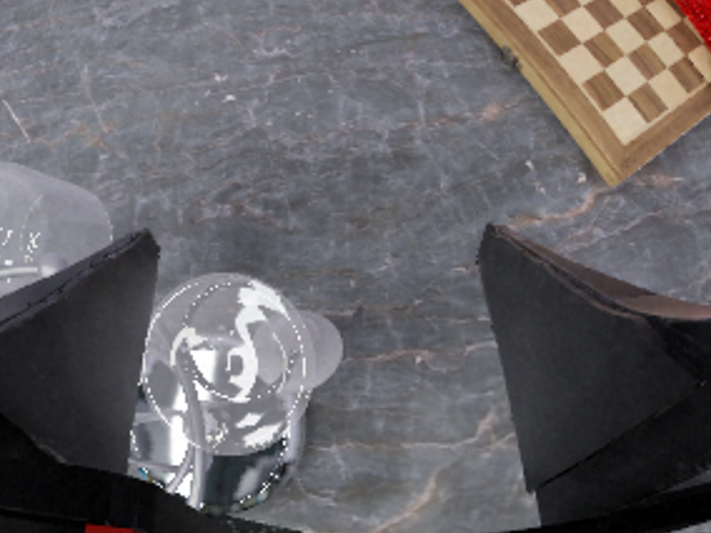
1. Depth ordering question: the brown wooden chessboard at <597, 38> in front of the clear wine glass at <246, 354> relative to the camera? (Y/N)
N
2. Could you tell me how far apart the clear wine glass at <246, 354> and the spot at <209, 476> really are?
Close to 24.9 centimeters.
3. What's the length of the vector from the spot at <697, 421> to the brown wooden chessboard at <597, 38>?
They're about 47.9 centimeters apart.
4. How far back from the lens is the spot at <209, 476>?
The camera is 40.7 centimeters from the spot at <209, 476>.
5. is the spot at <474, 281> behind the spot at <13, 336> depth-wise
(Y/N)
Y
6. Find the distance between the spot at <664, 486> and the camera.
That's 7.2 centimeters.
7. Judging by depth only, is the spot at <687, 376> nearer to the viewer than the spot at <379, 38>? (Y/N)
Y
